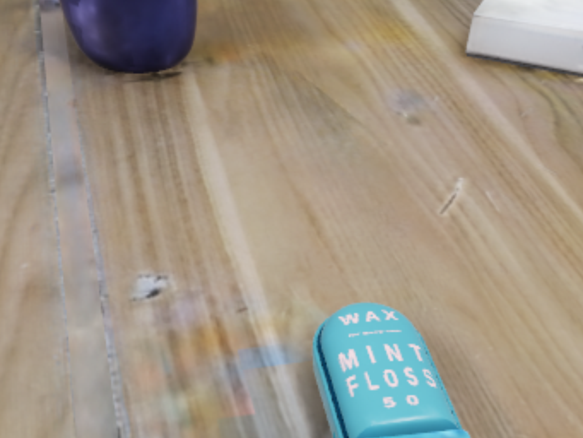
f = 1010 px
Q: Who is nearer to the camera, the white box at (517, 19) or the spot at (58, 325)?
A: the spot at (58, 325)
Q: Could you estimate how far the dark blue mug at (147, 21) is from the camera, in cm?
A: 62.5 cm
Q: Depth to the teal floss container at (370, 372), please. Report lengths in cm.
A: 39.1 cm
Q: Along the viewing direction, how far away is the spot at (190, 122), in cm?
A: 60.6 cm
Q: How far does the camera sit from the spot at (322, 57), in cm?
A: 68.0 cm
Q: what depth is the spot at (421, 79) at
Report lengths in cm.
A: 65.7 cm
